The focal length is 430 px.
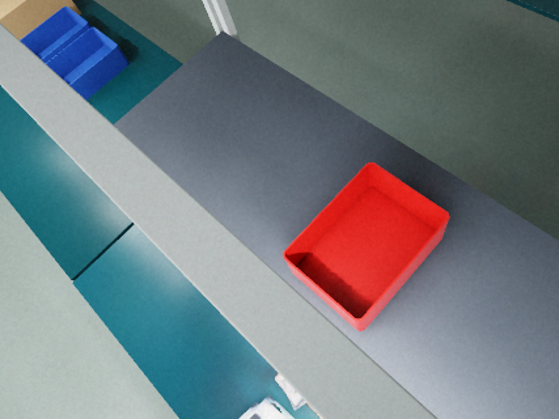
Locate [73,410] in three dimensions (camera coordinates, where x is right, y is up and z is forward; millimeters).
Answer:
(-1012, -992, 2198)

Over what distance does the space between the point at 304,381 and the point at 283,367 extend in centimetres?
2.8

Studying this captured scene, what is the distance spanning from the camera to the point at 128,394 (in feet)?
7.13

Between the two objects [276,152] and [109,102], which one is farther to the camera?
[109,102]

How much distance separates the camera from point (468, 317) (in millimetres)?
902

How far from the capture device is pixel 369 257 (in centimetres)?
99.9

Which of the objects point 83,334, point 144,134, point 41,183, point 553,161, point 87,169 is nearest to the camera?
point 87,169

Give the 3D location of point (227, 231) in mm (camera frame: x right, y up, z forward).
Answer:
(-67, -28, 565)

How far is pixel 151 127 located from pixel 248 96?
0.999ft

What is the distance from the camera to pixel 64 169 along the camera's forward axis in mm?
1892

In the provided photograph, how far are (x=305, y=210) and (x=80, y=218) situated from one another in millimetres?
1088

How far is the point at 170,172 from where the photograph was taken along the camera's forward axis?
1230mm

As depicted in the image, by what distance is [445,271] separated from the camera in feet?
3.12

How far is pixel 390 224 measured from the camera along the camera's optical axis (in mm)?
1022

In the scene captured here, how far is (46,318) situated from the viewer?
245.0 cm

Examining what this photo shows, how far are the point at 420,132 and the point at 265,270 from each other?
7.083 feet

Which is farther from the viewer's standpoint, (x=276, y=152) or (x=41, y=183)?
(x=41, y=183)
